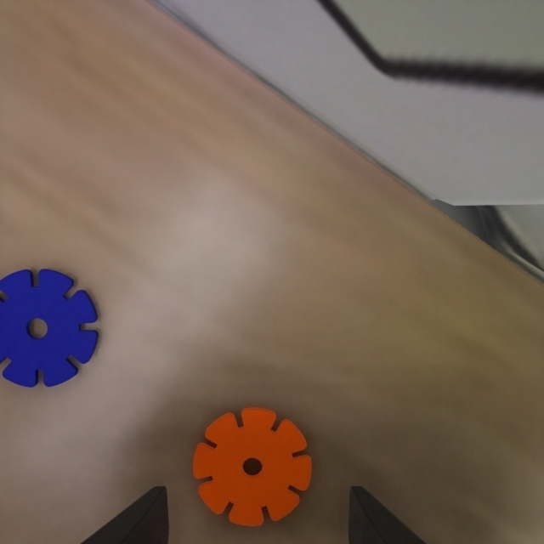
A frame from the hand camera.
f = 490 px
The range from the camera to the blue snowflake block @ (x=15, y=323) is 14 centimetres.
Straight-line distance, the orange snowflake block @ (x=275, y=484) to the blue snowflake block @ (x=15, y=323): 8 centimetres.
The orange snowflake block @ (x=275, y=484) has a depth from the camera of 14 centimetres.
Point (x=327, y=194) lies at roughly 14 centimetres from the camera.
